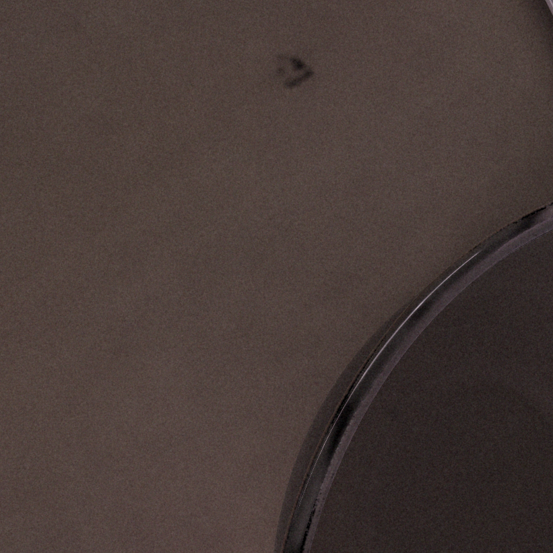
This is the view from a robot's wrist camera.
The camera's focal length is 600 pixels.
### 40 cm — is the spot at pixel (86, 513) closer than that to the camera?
yes

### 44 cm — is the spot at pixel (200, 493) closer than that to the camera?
yes

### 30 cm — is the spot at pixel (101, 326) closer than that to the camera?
yes

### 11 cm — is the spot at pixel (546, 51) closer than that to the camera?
no

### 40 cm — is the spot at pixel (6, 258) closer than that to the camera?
yes

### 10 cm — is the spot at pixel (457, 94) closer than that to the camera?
no

